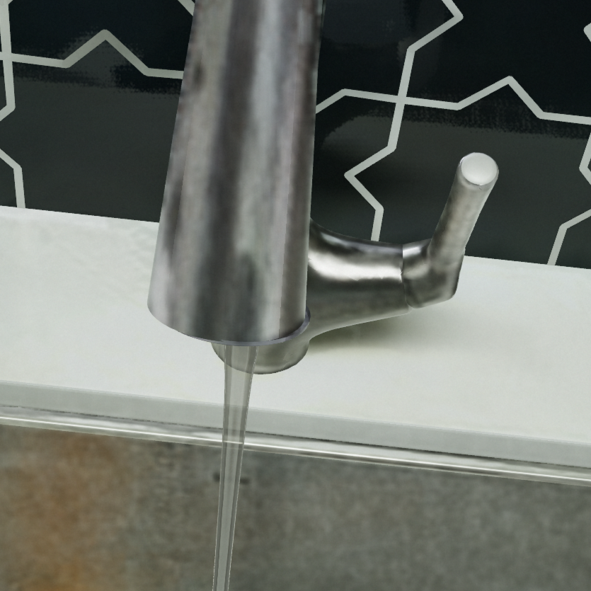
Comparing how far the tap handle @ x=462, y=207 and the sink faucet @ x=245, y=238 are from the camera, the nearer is the sink faucet.
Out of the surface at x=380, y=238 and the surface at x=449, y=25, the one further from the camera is the surface at x=380, y=238.
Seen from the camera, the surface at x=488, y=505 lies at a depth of 60.9 cm.
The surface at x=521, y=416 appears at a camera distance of 59.5 cm.
